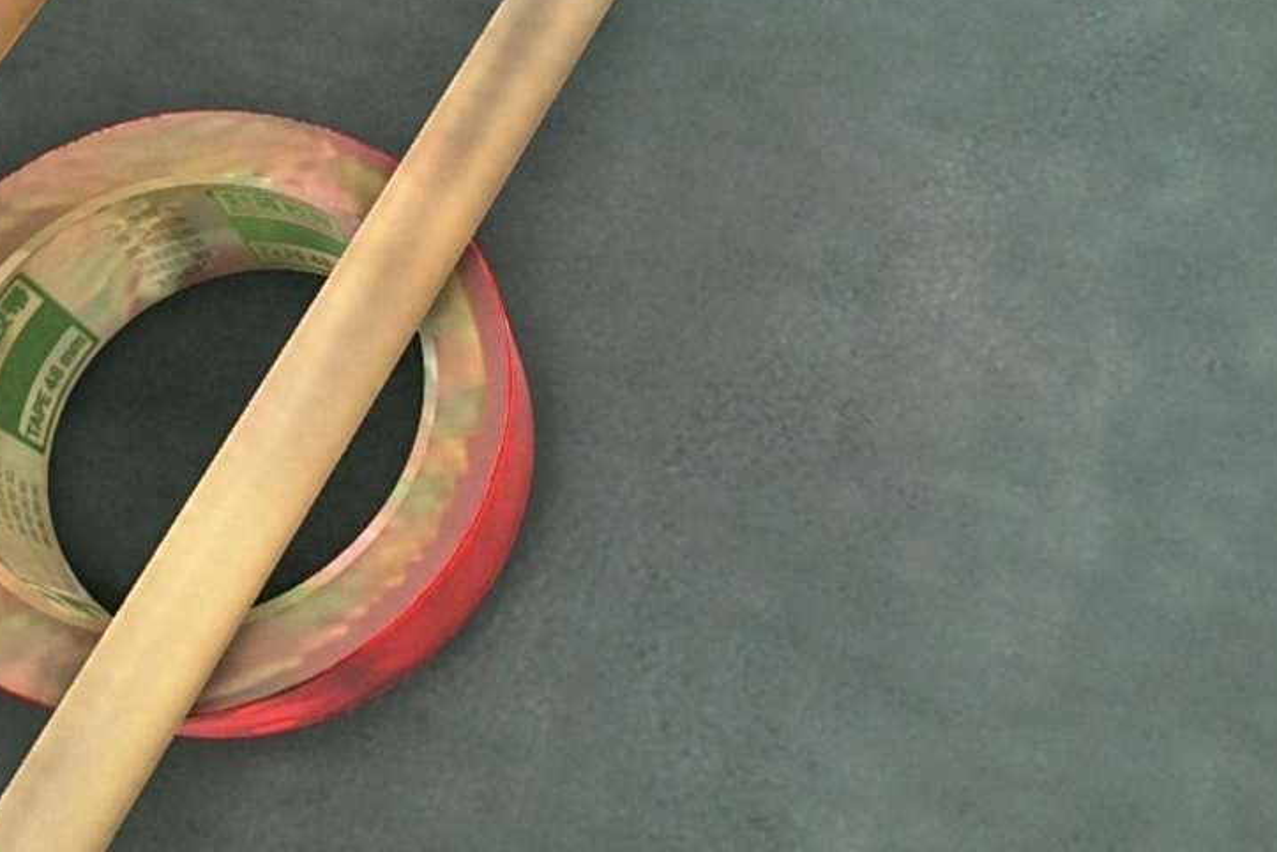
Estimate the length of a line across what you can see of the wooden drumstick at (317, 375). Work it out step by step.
Physical span ≈ 1.6 cm
Edge pixels: (281, 353), (368, 408)
Span in pixels = √((368 - 281)² + (408 - 353)²) = 103 px
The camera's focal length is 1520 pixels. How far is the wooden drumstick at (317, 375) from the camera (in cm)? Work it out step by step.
Depth = focal length · physical span / span in pixels = 1520 · 1.6 / 103 = 23.6 cm
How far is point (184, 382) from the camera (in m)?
0.293
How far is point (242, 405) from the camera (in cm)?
29.3
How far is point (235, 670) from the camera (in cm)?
23.7
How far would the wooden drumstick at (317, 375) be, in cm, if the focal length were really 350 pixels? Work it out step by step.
Depth = focal length · physical span / span in pixels = 350 · 1.6 / 103 = 5.4 cm
